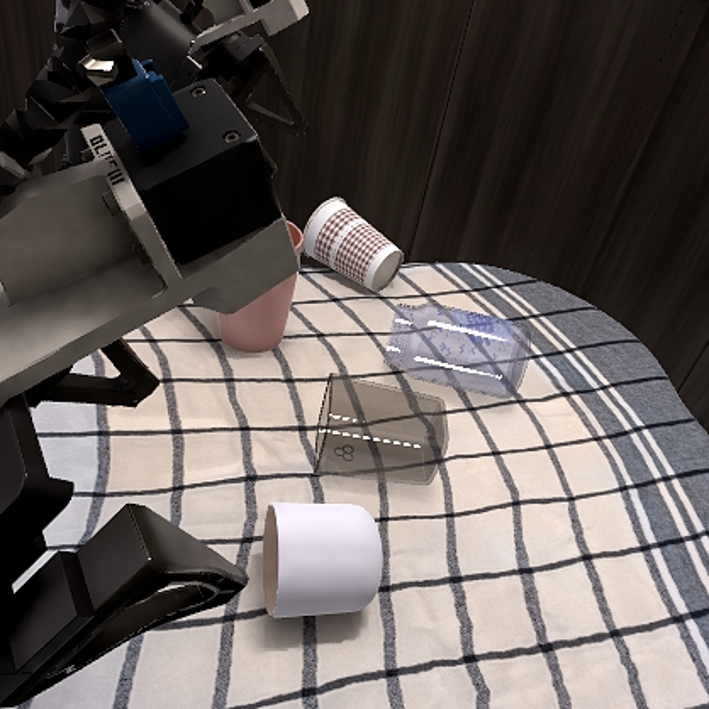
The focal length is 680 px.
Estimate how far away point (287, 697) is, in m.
0.386
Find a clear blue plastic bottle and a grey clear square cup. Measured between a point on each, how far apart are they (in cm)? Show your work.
Clear blue plastic bottle: pixel (453, 358), depth ≈ 58.8 cm
Grey clear square cup: pixel (350, 423), depth ≈ 48.2 cm
Offset across the image ≈ 10.3 cm
Depth offset = 58.8 − 48.2 = 10.6 cm
Total distance = √(offset across the image² + depth offset²) = √(10.3² + 10.6²) = 14.8 cm
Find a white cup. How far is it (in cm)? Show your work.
Location: (297, 547)
Opposite edges: (323, 504), (323, 613)
Span in the image = 613 − 504 = 109 px
Real span ≈ 6.4 cm
Depth = focal length × real span ÷ span in the image = 680 × 6.4 ÷ 109 = 39.9 cm
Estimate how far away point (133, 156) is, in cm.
15.3
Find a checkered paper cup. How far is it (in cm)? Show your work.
Location: (343, 226)
Opposite edges: (310, 215), (389, 284)
Span in the image = √((389 − 310)² + (284 − 215)²) = 105 px
Real span ≈ 11.3 cm
Depth = focal length × real span ÷ span in the image = 680 × 11.3 ÷ 105 = 73.2 cm
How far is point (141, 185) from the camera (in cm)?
14.7
